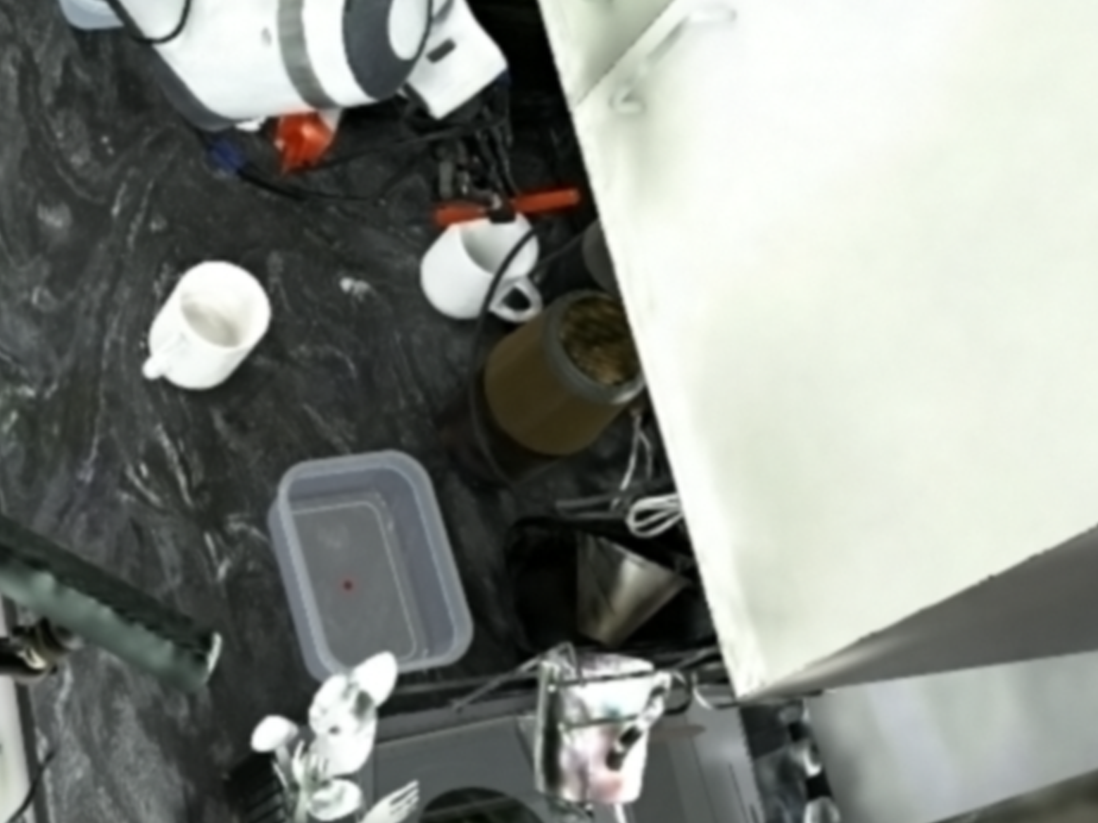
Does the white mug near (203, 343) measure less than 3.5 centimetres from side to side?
No
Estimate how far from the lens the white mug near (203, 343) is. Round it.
Somewhere near 150 centimetres.
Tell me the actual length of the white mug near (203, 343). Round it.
11 centimetres.
